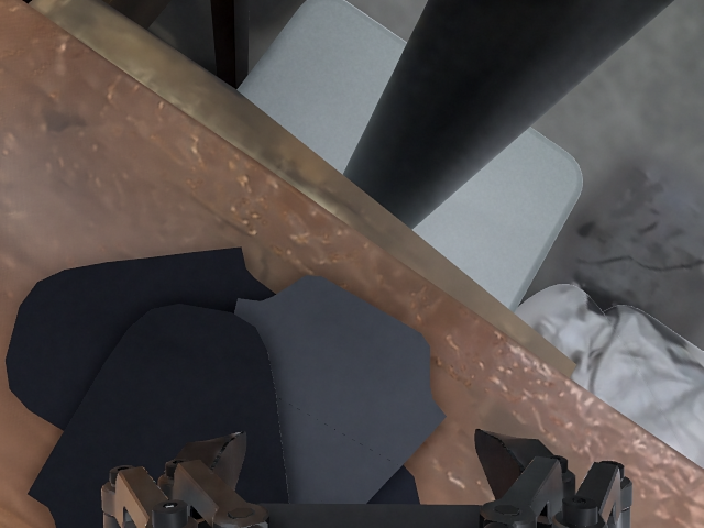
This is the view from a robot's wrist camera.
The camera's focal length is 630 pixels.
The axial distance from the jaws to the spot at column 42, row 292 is 5.4 centimeters.
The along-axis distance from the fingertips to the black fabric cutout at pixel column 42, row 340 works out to 5.0 centimeters.
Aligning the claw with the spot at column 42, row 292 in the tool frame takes 14.2 centimeters left and 4.9 centimeters up.
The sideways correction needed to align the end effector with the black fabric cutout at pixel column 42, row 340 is 14.0 centimeters left.
